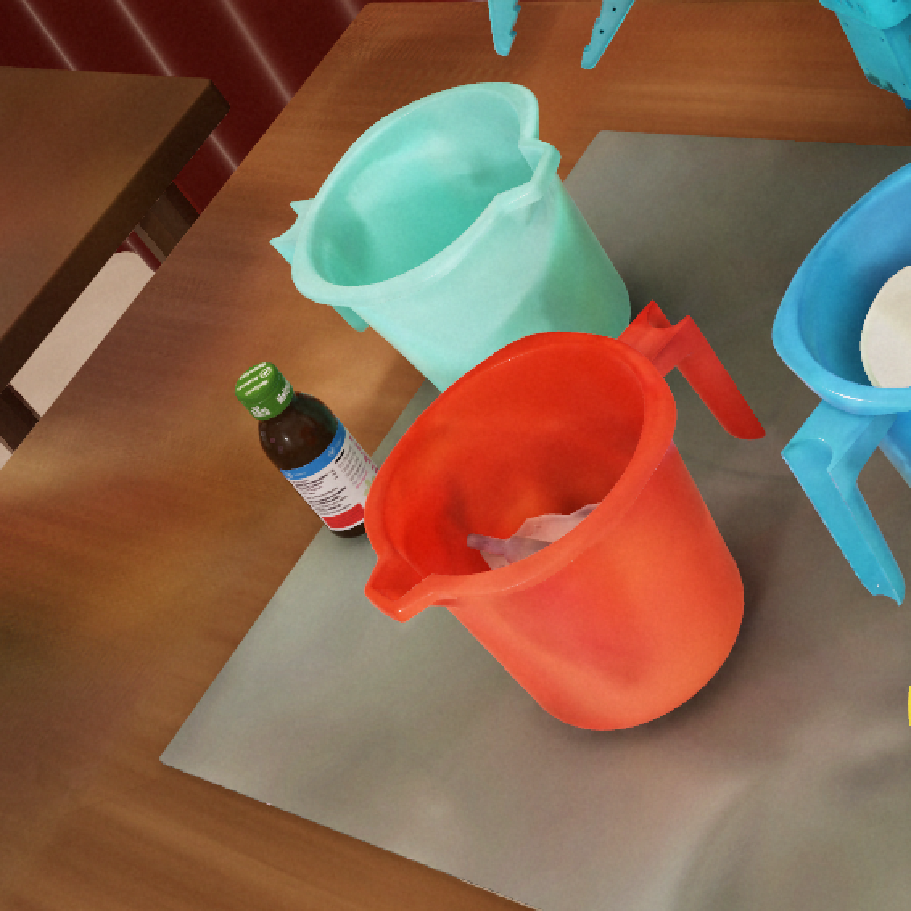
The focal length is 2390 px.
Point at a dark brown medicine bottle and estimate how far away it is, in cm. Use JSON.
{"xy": [321, 449], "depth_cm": 107.1}
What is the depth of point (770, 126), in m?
1.149
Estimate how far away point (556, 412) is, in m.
0.952
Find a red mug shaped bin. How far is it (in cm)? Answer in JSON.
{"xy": [570, 409], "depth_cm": 94.9}
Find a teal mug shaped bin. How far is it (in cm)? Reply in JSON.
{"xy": [483, 229], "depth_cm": 99.9}
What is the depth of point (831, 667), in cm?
90.7
